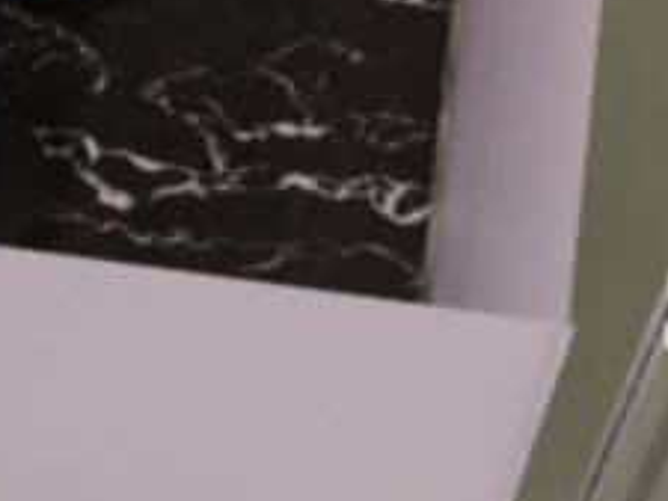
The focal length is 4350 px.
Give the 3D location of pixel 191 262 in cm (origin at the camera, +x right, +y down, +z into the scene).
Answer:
(-8.3, 0.7, 254.4)

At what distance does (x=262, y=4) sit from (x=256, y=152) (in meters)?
0.097

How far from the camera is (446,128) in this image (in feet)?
8.566

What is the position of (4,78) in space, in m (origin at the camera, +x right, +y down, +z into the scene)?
(-0.195, -0.102, 2.577)

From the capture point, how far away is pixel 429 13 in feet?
8.586

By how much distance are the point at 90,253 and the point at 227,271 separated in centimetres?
8.0

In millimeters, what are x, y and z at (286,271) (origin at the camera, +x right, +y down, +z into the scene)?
(-28, 12, 2547)

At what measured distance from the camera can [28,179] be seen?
2.536m

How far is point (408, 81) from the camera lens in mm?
2599

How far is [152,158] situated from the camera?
256.6 centimetres

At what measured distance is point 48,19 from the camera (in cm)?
259.4

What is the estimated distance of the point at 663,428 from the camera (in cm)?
164.7

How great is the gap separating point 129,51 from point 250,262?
151 mm

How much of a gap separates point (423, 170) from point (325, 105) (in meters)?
0.071

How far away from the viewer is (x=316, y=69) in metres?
2.597

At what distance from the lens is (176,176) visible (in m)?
2.564
